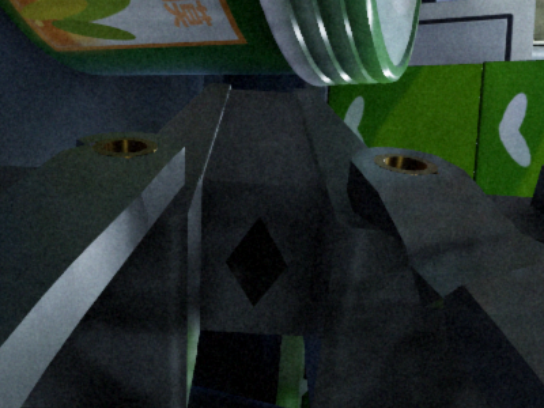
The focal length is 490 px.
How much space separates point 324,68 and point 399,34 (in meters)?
0.022

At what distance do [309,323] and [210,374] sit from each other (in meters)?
0.210

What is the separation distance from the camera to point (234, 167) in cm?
6.0

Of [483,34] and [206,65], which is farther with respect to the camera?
[483,34]

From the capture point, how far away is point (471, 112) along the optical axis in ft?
0.859

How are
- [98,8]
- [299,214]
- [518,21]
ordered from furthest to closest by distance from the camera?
[518,21], [98,8], [299,214]

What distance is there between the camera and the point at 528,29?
38.1 cm

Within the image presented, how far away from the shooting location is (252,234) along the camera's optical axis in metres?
0.079

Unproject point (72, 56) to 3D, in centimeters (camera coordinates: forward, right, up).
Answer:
(13.1, -5.4, 4.0)

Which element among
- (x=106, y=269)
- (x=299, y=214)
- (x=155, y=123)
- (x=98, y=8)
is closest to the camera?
(x=106, y=269)

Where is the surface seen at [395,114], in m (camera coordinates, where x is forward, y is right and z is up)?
(0.276, 0.068, 0.050)

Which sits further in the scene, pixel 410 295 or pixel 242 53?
pixel 242 53

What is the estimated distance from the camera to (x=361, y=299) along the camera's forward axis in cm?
4.7

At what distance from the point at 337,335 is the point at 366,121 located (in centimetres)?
24.5

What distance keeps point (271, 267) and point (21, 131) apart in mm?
97

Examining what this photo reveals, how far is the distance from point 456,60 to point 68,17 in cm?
35.1

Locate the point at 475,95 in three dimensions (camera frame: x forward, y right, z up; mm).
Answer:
(262, 106, 57)

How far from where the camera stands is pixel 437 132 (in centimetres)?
26.8

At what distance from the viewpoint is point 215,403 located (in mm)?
182

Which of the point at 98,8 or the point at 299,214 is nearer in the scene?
the point at 299,214

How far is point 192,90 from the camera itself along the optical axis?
20.7 centimetres

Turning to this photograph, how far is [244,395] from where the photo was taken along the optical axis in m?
0.237

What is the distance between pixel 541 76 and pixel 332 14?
0.207 metres
